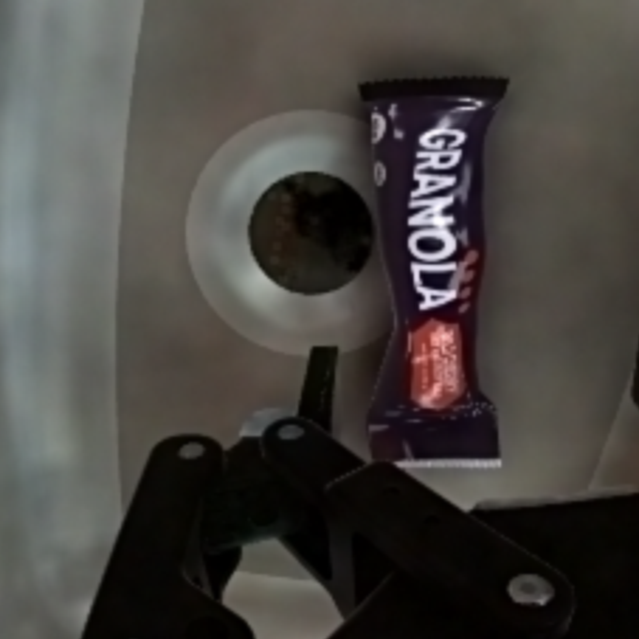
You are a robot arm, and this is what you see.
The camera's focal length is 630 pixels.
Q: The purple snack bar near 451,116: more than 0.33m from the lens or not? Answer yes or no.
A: no
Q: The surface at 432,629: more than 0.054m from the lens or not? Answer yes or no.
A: yes
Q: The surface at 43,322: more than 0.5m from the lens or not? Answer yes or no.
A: no
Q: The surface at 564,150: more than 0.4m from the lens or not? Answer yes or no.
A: no
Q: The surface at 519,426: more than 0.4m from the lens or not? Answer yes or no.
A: no
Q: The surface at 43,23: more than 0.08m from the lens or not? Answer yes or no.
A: yes
